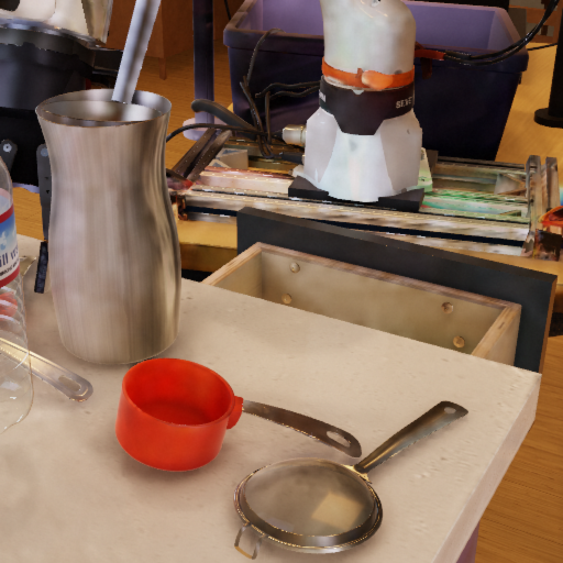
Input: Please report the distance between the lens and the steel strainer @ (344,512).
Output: Roughly 18.4 inches
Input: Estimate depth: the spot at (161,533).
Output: Roughly 18.8 inches
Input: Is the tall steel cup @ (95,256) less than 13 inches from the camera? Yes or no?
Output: No
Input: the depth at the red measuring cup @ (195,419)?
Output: Roughly 21.8 inches
